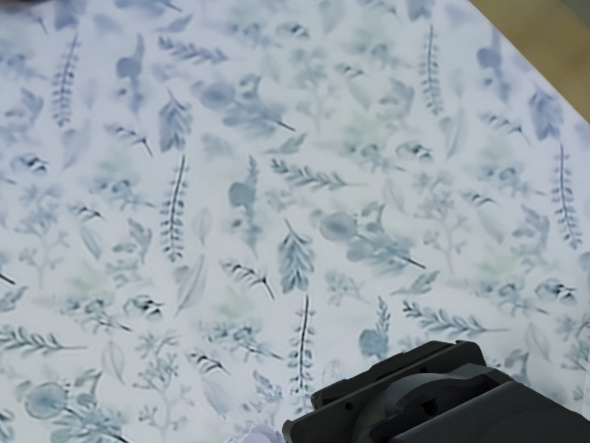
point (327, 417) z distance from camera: 622mm
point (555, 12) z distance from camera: 1635mm
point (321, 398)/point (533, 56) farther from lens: Point (533, 56)
